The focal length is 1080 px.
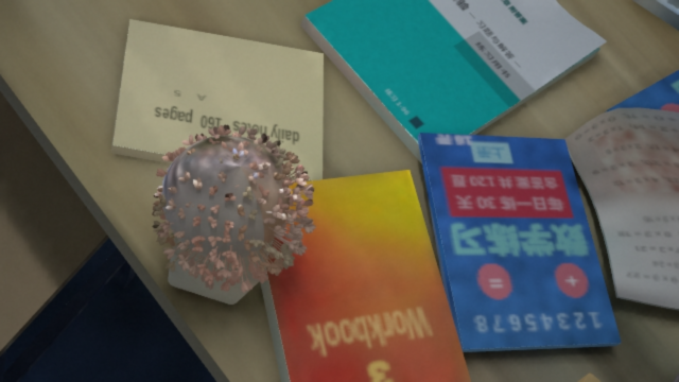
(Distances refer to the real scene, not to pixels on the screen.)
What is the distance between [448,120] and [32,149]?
0.50m

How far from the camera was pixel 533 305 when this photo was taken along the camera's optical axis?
37.78 inches

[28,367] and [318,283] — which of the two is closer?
[318,283]

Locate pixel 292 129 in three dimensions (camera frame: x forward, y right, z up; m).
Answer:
(0.985, -0.043, 0.056)

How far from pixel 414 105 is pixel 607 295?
254 mm

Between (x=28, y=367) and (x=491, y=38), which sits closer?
(x=491, y=38)

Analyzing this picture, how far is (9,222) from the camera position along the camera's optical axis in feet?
3.89

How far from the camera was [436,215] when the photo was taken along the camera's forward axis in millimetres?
975

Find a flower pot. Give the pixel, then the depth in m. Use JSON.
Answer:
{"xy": [249, 183], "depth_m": 0.779}

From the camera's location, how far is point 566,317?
96.4 cm

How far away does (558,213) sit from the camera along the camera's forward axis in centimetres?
101.6

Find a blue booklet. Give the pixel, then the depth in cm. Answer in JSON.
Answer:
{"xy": [665, 92], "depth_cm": 115.1}

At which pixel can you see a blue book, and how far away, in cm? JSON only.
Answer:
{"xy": [527, 226], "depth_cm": 99.9}

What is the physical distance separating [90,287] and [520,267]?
0.73 m

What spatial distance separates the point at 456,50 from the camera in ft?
3.56

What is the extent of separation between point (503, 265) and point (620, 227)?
0.14 metres

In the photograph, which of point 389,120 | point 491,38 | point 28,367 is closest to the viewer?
point 389,120

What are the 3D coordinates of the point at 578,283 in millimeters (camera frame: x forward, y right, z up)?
(985, 219, -85)

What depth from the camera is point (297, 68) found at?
3.345 ft

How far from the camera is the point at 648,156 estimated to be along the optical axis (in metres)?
1.09
